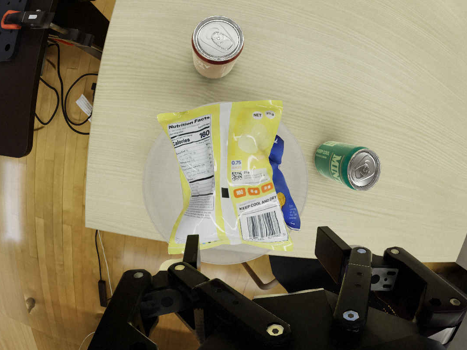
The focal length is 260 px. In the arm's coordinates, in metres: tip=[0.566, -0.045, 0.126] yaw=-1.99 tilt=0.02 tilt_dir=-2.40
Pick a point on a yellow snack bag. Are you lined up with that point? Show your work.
Yellow snack bag: at (226, 182)
Spot straight below the gripper: (241, 206)
Gap right in the picture ≈ -0.012 m
Gap up in the picture ≈ 0.021 m
Picture right, in the arm's axes = (cos(yaw), sin(yaw)) = (cos(-1.99), sin(-1.99)) = (-0.407, -0.913)
Picture up, in the arm's axes = (-sin(yaw), cos(yaw)) = (0.913, -0.407)
Move = gap right × picture right + gap up × picture up = -0.012 × (-0.407, -0.913) + 0.021 × (0.913, -0.407) = (0.024, 0.002) m
New position = tip + move = (0.566, -0.045) + (0.024, 0.002) = (0.590, -0.043) m
Distance to move = √(0.024² + 0.002²) = 0.024 m
Lined up (within 0.02 m)? 0.024 ≥ 0.02, so no
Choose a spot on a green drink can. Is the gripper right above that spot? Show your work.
Green drink can: at (350, 160)
Spot straight below the gripper: (241, 206)
Gap right in the picture ≈ 0.143 m
Gap up in the picture ≈ 0.034 m
Picture right, in the arm's axes = (cos(yaw), sin(yaw)) = (cos(-1.99), sin(-1.99)) = (-0.407, -0.913)
Picture up, in the arm's axes = (-sin(yaw), cos(yaw)) = (0.913, -0.407)
Move = gap right × picture right + gap up × picture up = 0.143 × (-0.407, -0.913) + 0.034 × (0.913, -0.407) = (-0.027, -0.144) m
New position = tip + move = (0.566, -0.045) + (-0.027, -0.144) = (0.539, -0.189) m
Distance to move = √((-0.027)² + (-0.144)²) = 0.147 m
Lined up (within 0.02 m)? 0.147 ≥ 0.02, so no
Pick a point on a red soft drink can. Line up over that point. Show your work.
Red soft drink can: at (223, 50)
Spot straight below the gripper: (241, 206)
Gap right in the picture ≈ -0.007 m
Gap up in the picture ≈ 0.156 m
Picture right, in the arm's axes = (cos(yaw), sin(yaw)) = (cos(-1.99), sin(-1.99)) = (-0.407, -0.913)
Picture up, in the arm's axes = (-sin(yaw), cos(yaw)) = (0.913, -0.407)
Move = gap right × picture right + gap up × picture up = -0.007 × (-0.407, -0.913) + 0.156 × (0.913, -0.407) = (0.145, -0.057) m
New position = tip + move = (0.566, -0.045) + (0.145, -0.057) = (0.711, -0.102) m
Distance to move = √(0.145² + (-0.057)²) = 0.156 m
Lined up to begin with (within 0.02 m)? 0.156 ≥ 0.02, so no
